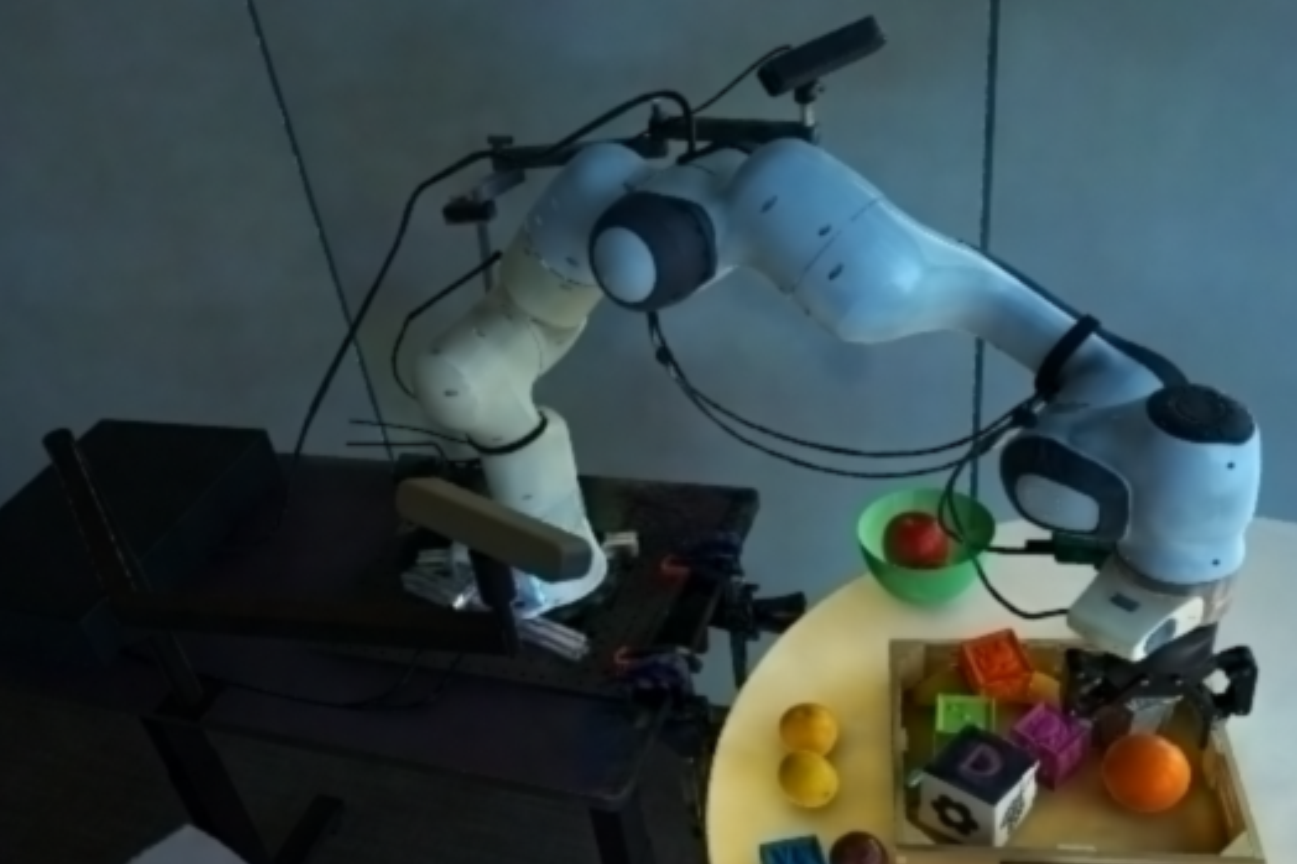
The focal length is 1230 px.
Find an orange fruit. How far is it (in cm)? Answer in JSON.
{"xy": [1162, 773], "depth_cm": 111.1}
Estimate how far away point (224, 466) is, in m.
1.907
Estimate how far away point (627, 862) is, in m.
1.859
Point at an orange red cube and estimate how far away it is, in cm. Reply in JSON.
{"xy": [1008, 672], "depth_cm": 122.0}
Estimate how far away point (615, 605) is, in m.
1.575
